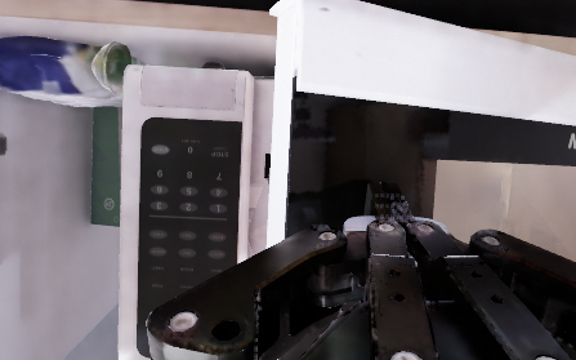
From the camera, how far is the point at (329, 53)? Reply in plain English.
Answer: Around 15.5 centimeters.
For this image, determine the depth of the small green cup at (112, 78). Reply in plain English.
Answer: The depth is 36.7 centimeters.
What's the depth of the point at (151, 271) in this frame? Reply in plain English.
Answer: About 34.3 centimeters.
